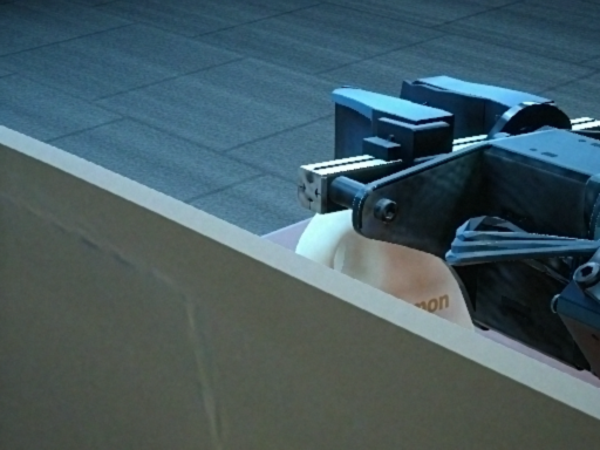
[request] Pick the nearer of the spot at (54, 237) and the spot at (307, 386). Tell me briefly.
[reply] The spot at (307, 386), by the look of it.
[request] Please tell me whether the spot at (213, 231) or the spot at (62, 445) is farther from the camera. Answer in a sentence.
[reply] The spot at (62, 445) lies farther out.
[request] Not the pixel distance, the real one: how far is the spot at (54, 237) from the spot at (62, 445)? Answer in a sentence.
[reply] I'd say 59 mm.
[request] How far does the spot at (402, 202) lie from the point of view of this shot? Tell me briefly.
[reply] Close to 310 mm.
